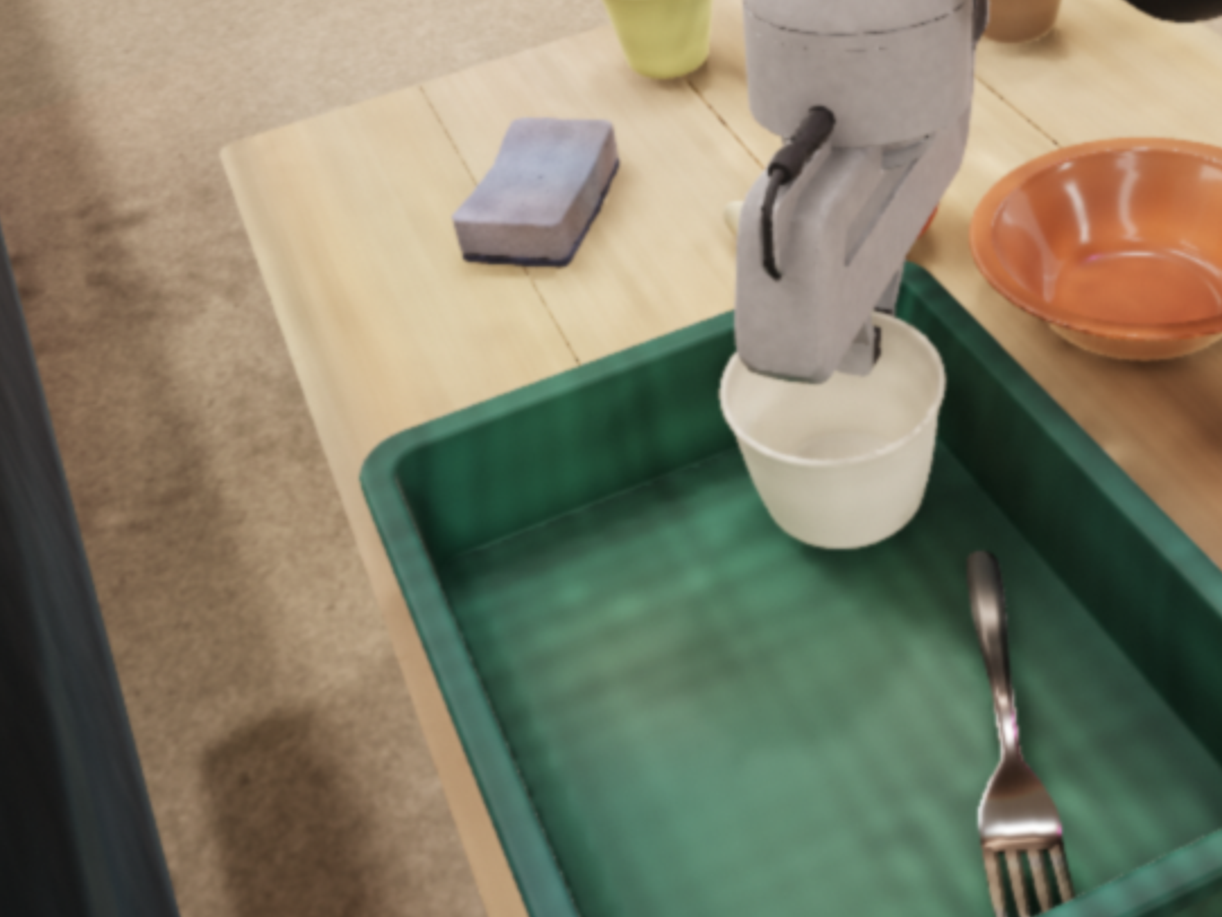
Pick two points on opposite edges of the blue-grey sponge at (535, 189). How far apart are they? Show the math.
True span ≈ 6.7 cm
Edges: (494, 165), (591, 223)
Apparent span = √((591 - 494)² + (223 - 165)²) = 113 px
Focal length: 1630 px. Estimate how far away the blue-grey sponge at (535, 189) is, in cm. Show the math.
Depth = focal length × true span / apparent span = 1630 × 6.7 / 113 = 96.6 cm
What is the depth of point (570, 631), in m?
0.697
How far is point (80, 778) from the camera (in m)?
1.008
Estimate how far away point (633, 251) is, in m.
0.910
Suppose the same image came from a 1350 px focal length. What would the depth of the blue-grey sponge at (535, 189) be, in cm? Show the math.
Depth = focal length × true span / apparent span = 1350 × 6.7 / 113 = 80.0 cm
